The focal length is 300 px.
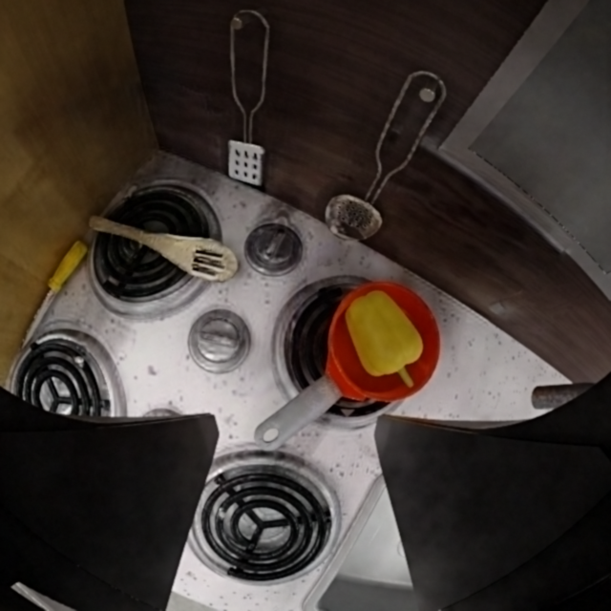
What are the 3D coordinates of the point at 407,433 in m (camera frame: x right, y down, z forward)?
(0.026, 0.033, 0.071)

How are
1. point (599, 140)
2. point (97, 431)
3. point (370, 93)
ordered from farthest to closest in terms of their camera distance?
point (370, 93)
point (599, 140)
point (97, 431)

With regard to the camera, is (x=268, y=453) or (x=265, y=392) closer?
(x=268, y=453)

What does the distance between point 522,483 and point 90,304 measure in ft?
0.994

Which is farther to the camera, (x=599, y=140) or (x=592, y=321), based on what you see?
(x=592, y=321)

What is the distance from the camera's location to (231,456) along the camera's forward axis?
8.39 inches

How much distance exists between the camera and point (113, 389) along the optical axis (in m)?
0.207

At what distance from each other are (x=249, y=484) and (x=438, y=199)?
0.850 feet

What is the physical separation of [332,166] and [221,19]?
13.7 centimetres

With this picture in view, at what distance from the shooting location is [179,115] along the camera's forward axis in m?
0.225

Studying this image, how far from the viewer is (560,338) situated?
243 millimetres

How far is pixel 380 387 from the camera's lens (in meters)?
0.233

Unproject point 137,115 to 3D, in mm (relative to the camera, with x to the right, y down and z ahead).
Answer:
(-161, -182, 222)

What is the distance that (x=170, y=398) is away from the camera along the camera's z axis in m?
0.224

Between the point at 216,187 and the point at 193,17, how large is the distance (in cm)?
17.1

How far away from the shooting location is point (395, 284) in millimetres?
229

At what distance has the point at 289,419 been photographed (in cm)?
18.5
